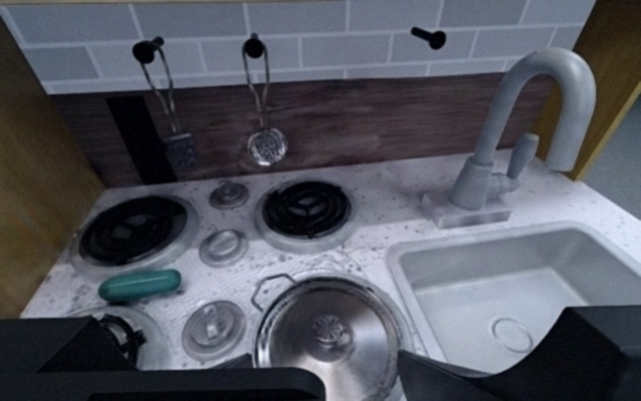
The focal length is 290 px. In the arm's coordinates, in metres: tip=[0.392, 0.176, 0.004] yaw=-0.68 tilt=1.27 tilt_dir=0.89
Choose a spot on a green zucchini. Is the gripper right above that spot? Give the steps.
Green zucchini: at (127, 292)
Where the gripper would land: (324, 389)
Offset right in the image: about -0.177 m
Offset up in the image: about 0.091 m
Image right, in the arm's axes = (cos(yaw), sin(yaw)) = (cos(-0.68), sin(-0.68)) = (0.778, -0.629)
Image up, in the arm's axes = (-sin(yaw), cos(yaw)) = (0.629, 0.778)
Move = offset right * image right + offset up * image up = -0.177 * (0.778, -0.629) + 0.091 * (0.629, 0.778) = (-0.080, 0.182) m
New position = tip + move = (0.392, 0.176) + (-0.080, 0.182) = (0.312, 0.358) m
Distance to move = sqrt((-0.080)^2 + 0.182^2) = 0.199 m
Lined up (within 0.02 m)? 0.199 >= 0.02, so no
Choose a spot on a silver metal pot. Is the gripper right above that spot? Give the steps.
Silver metal pot: at (399, 341)
Where the gripper would land: (324, 389)
Offset right in the image: about 0.051 m
Offset up in the image: about 0.027 m
Image right, in the arm's axes = (cos(yaw), sin(yaw)) = (cos(-0.68), sin(-0.68)) = (0.778, -0.629)
Image up, in the arm's axes = (-sin(yaw), cos(yaw)) = (0.629, 0.778)
Move = offset right * image right + offset up * image up = 0.051 * (0.778, -0.629) + 0.027 * (0.629, 0.778) = (0.057, -0.011) m
New position = tip + move = (0.392, 0.176) + (0.057, -0.011) = (0.449, 0.165) m
Distance to move = sqrt(0.057^2 + (-0.011)^2) = 0.058 m
Lined up (within 0.02 m)? 0.058 >= 0.02, so no
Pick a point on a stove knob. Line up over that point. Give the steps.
Stove knob: at (216, 323)
Where the gripper would land: (324, 389)
Offset right in the image: about -0.088 m
Offset up in the image: about 0.060 m
Image right, in the arm's axes = (cos(yaw), sin(yaw)) = (cos(-0.68), sin(-0.68)) = (0.778, -0.629)
Image up, in the arm's axes = (-sin(yaw), cos(yaw)) = (0.629, 0.778)
Move = offset right * image right + offset up * image up = -0.088 * (0.778, -0.629) + 0.060 * (0.629, 0.778) = (-0.031, 0.102) m
New position = tip + move = (0.392, 0.176) + (-0.031, 0.102) = (0.361, 0.278) m
Distance to move = sqrt((-0.031)^2 + 0.102^2) = 0.107 m
Already lined up (within 0.02 m)? 0.107 >= 0.02, so no
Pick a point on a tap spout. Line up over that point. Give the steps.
Tap spout: at (579, 96)
Where the gripper would land: (324, 389)
Offset right in the image: about 0.188 m
Offset up in the image: about 0.144 m
Image right, in the arm's axes = (cos(yaw), sin(yaw)) = (cos(-0.68), sin(-0.68)) = (0.778, -0.629)
Image up, in the arm's axes = (-sin(yaw), cos(yaw)) = (0.629, 0.778)
Move = offset right * image right + offset up * image up = 0.188 * (0.778, -0.629) + 0.144 * (0.629, 0.778) = (0.237, -0.006) m
New position = tip + move = (0.392, 0.176) + (0.237, -0.006) = (0.629, 0.170) m
Distance to move = sqrt(0.237^2 + (-0.006)^2) = 0.237 m
Already lined up (within 0.02 m)? 0.237 >= 0.02, so no
